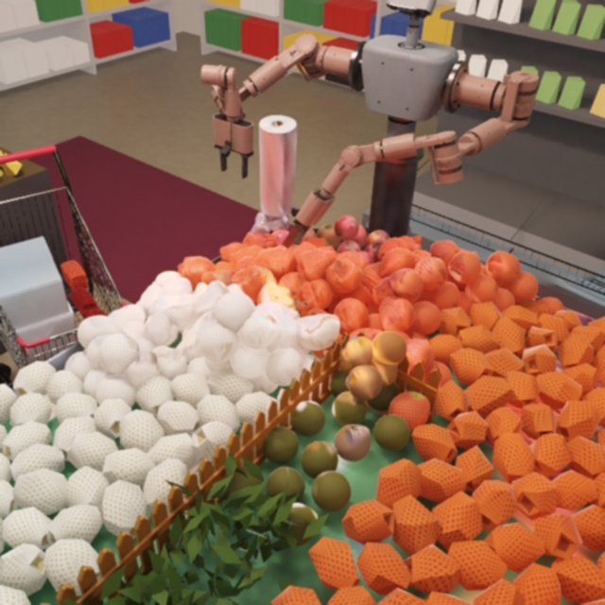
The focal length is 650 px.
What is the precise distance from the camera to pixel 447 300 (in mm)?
1735

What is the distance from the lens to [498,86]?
2.039 metres

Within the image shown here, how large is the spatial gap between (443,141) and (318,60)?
695 millimetres

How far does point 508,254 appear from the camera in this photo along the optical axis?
180.0 centimetres

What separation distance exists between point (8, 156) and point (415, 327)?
5.894ft

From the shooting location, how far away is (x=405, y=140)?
1.898m

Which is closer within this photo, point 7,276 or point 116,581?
point 116,581

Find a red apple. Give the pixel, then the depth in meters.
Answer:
(345, 233), 2.102 meters

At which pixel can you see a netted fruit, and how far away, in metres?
(247, 278), 1.716 metres

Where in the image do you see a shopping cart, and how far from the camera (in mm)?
(41, 150), 2604 mm

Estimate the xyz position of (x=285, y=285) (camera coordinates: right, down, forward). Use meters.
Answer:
(-0.044, -0.046, 1.728)

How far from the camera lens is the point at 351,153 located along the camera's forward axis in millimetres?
1937

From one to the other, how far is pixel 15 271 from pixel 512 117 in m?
1.788

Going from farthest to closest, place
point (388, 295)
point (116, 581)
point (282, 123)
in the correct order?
point (282, 123), point (388, 295), point (116, 581)

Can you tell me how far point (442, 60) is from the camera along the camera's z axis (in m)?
2.049

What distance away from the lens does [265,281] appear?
170.8 centimetres

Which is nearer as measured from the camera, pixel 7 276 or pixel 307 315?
pixel 307 315

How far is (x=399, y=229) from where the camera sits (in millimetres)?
2480

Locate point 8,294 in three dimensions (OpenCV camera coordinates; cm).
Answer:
(-101.3, -2.8, 224.2)

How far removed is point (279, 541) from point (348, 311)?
24.46 inches
